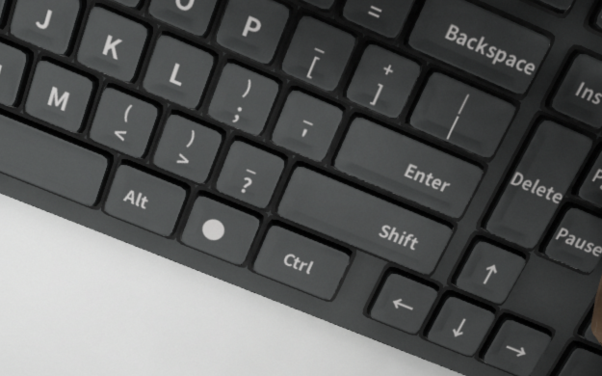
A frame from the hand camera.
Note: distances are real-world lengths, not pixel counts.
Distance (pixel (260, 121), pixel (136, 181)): 4.1 cm.
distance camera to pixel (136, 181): 18.4 cm.
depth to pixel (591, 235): 18.4 cm.
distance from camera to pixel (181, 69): 17.5 cm.
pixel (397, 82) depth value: 17.4 cm.
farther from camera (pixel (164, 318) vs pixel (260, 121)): Pixel (164, 318).
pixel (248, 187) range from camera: 18.4 cm.
